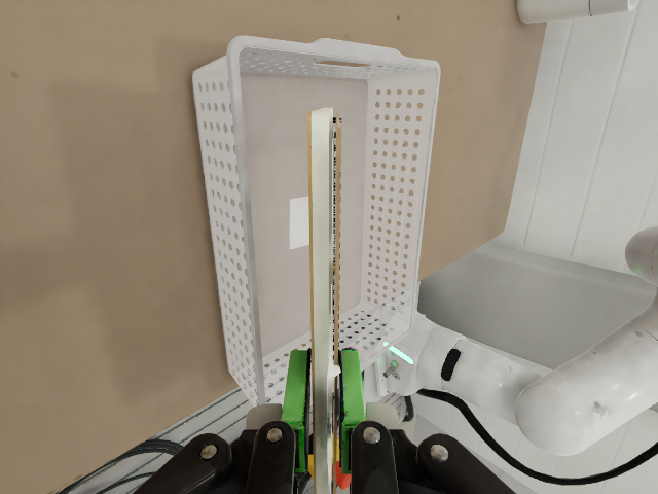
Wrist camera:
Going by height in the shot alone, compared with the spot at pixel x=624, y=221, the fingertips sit lower.
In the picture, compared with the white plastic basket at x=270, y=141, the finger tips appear lower.
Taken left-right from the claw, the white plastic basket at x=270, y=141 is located 0.05 meters left.
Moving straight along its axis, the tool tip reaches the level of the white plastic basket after 0.20 meters.
